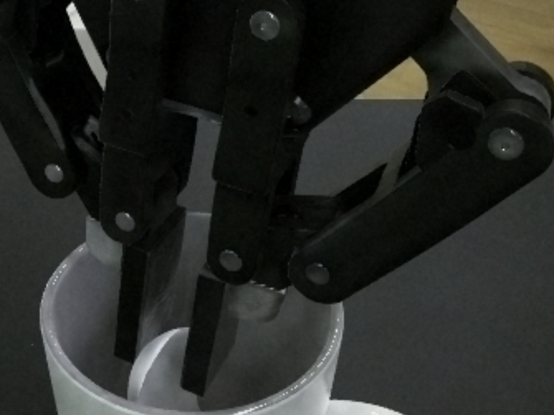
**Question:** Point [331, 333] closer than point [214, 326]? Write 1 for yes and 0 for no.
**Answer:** 0

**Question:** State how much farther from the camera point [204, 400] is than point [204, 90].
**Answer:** ~14.3 centimeters.

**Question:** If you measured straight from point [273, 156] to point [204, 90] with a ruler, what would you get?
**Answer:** ~1.9 centimeters.

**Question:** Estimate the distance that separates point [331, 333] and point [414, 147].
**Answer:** ~8.0 centimeters.

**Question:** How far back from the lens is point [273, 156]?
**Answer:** ~15.2 centimeters.

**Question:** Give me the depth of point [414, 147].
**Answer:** ~15.3 centimeters.

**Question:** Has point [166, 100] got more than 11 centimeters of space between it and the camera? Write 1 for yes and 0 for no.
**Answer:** 1

